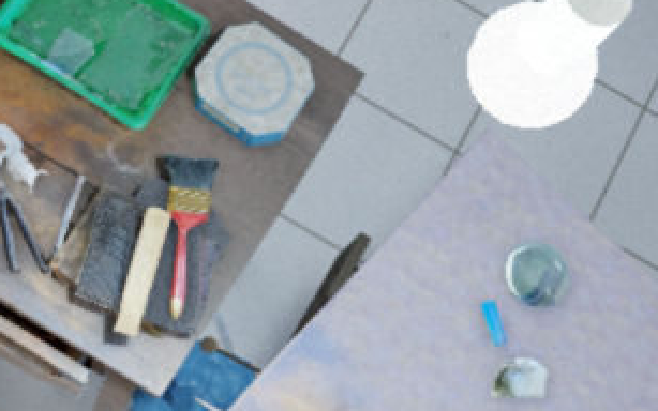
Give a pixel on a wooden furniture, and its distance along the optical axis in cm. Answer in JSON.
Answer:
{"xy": [65, 358], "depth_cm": 159.4}

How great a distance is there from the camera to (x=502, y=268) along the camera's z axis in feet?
5.567

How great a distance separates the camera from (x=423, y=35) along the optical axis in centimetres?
269.4

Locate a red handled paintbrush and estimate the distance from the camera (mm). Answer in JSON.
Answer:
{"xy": [185, 187], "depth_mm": 1593}

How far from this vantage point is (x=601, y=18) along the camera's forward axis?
2.288ft

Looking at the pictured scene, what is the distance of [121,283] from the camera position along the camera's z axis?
155.3cm

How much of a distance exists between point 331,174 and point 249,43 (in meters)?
0.906

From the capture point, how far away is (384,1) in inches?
106.21

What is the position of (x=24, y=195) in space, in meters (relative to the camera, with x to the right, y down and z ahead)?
(-0.378, -0.012, 1.597)

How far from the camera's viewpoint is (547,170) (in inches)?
105.03

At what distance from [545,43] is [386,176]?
185.1 cm

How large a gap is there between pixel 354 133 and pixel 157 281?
1086 mm

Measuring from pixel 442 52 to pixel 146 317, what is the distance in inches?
51.30

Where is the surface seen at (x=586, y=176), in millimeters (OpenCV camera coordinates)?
(517, -58, 2683)

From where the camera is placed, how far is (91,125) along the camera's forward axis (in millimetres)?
1642

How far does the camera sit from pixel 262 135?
164.9 cm
